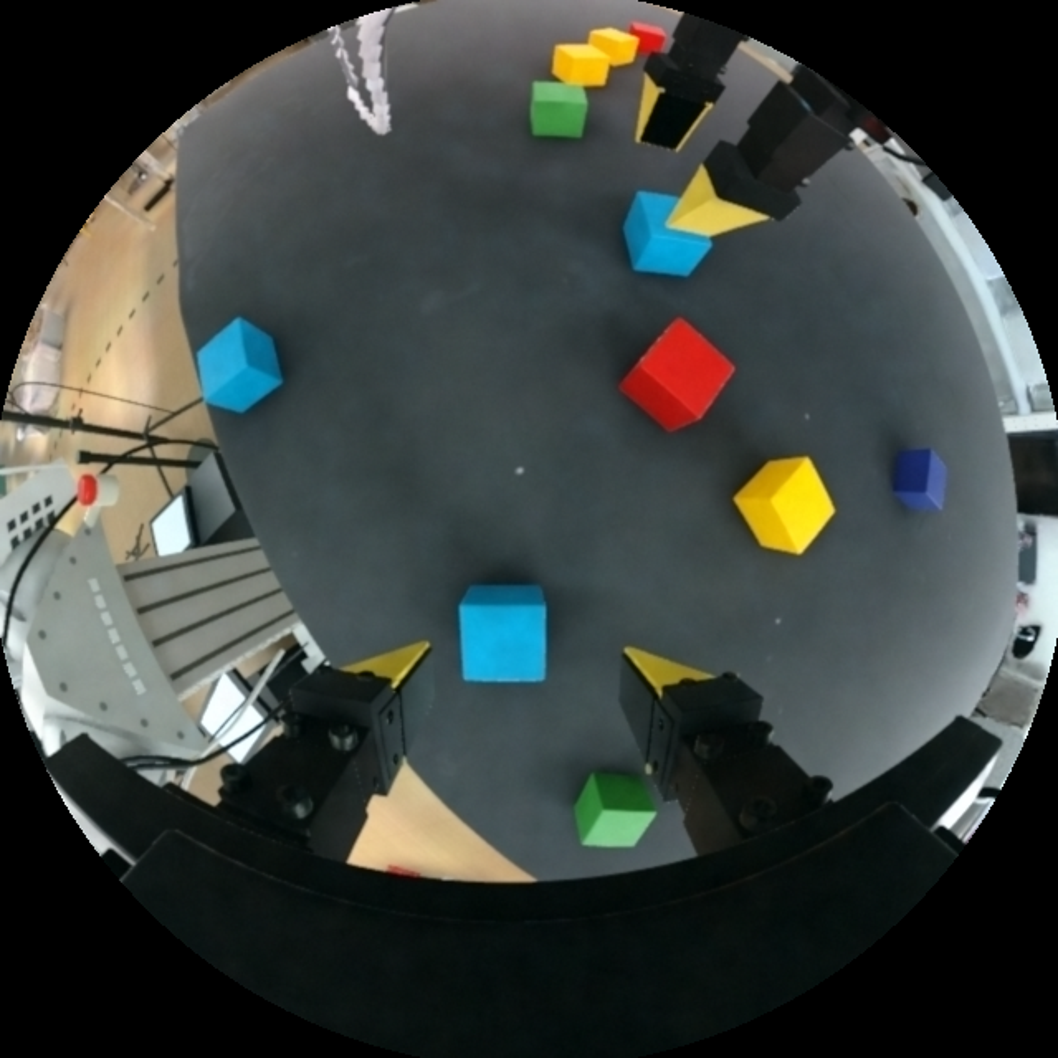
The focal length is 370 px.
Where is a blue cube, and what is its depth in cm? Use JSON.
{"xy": [511, 643], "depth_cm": 12.8}
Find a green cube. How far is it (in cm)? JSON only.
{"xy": [566, 114], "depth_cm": 11.6}
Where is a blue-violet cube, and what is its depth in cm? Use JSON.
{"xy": [916, 483], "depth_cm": 13.9}
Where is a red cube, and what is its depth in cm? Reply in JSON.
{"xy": [686, 387], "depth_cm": 12.2}
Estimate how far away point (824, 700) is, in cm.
16.9
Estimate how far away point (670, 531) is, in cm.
15.6
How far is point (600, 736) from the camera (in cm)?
16.4
